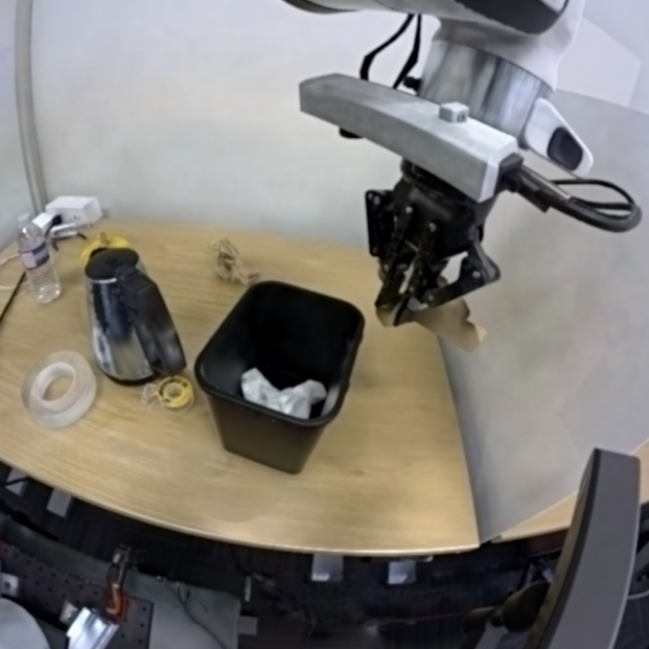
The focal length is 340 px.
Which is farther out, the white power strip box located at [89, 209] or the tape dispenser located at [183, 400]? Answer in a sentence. Looking at the white power strip box located at [89, 209] and the tape dispenser located at [183, 400], the one further back is the white power strip box.
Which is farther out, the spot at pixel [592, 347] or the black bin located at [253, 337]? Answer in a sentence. Looking at the spot at pixel [592, 347] and the black bin located at [253, 337], the one further back is the black bin located at [253, 337].
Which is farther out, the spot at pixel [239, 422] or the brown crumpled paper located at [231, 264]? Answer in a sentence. Looking at the spot at pixel [239, 422] and the brown crumpled paper located at [231, 264], the one further back is the brown crumpled paper located at [231, 264].
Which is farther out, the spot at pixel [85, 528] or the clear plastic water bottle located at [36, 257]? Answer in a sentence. Looking at the spot at pixel [85, 528] and the clear plastic water bottle located at [36, 257], the one further back is the spot at pixel [85, 528].
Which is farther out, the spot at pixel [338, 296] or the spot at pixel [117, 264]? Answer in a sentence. Looking at the spot at pixel [338, 296] and the spot at pixel [117, 264], the one further back is the spot at pixel [338, 296].
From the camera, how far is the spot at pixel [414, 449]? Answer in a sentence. The spot at pixel [414, 449] has a depth from the camera of 45.9cm.
